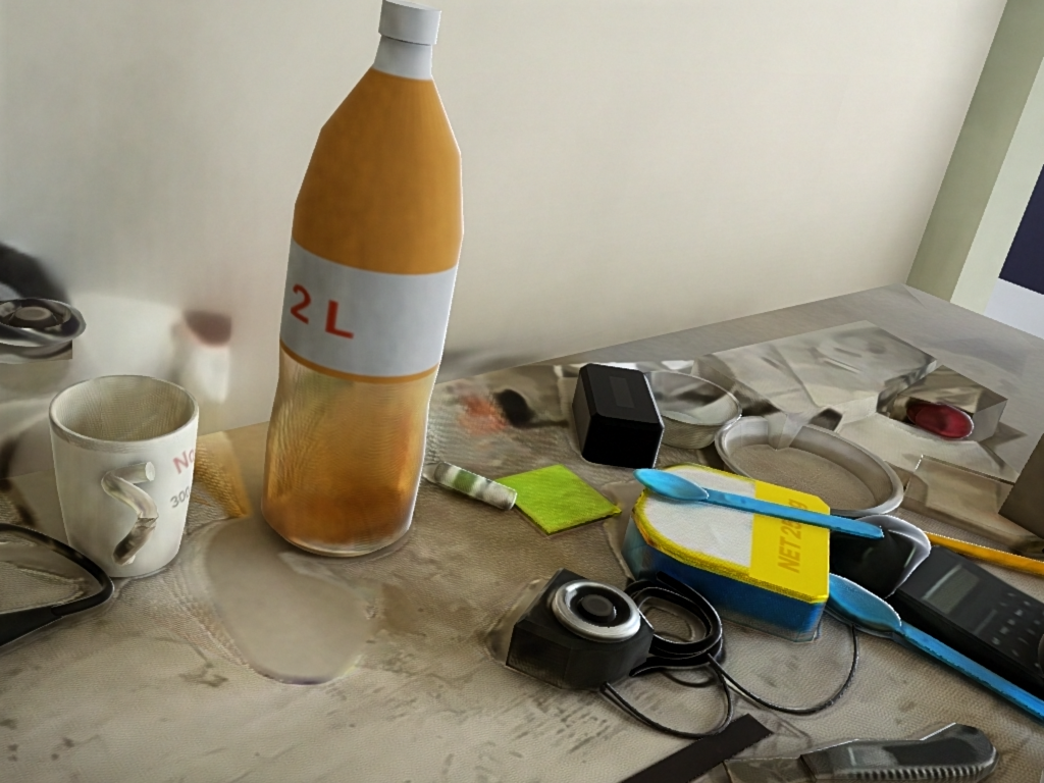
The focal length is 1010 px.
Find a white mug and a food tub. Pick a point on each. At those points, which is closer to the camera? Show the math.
White mug: at (134, 462), depth ≈ 57.2 cm
Food tub: at (750, 546), depth ≈ 70.5 cm
Depths: 57.2 < 70.5
Closer to the camera: white mug
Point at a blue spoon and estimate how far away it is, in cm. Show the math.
Pixel: (682, 492)
Edge pixels: (634, 476), (883, 539)
Size in the image = √((883 - 634)² + (539 - 476)²) = 257 px
Physical size ≈ 18.8 cm
Distance from the camera = focal length · physical size / size in the image = 1010 · 18.8 / 257 = 73.9 cm
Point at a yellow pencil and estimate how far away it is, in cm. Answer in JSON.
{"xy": [980, 553], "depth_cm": 81.7}
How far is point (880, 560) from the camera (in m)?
0.741
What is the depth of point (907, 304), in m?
1.430
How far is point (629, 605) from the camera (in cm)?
61.4
